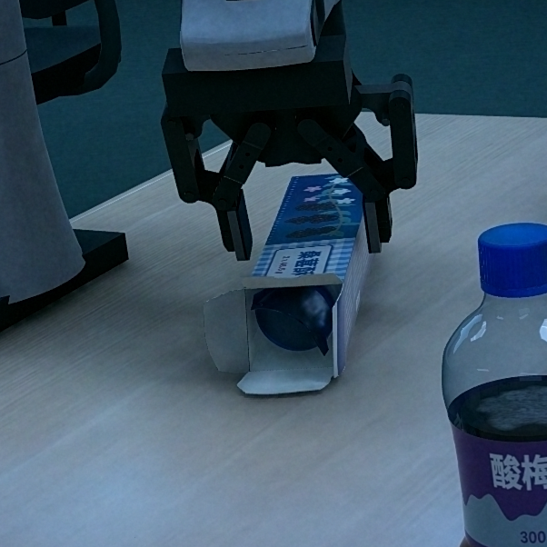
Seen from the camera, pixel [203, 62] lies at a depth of 846 mm.
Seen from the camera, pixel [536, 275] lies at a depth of 614 mm.
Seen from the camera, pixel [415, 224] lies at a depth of 1168 mm.
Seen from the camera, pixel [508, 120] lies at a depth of 1400 mm.
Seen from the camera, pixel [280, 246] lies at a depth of 994 mm.
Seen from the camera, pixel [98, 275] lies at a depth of 1134 mm.
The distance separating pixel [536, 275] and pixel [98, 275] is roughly 559 mm.
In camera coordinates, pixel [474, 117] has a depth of 1421 mm.
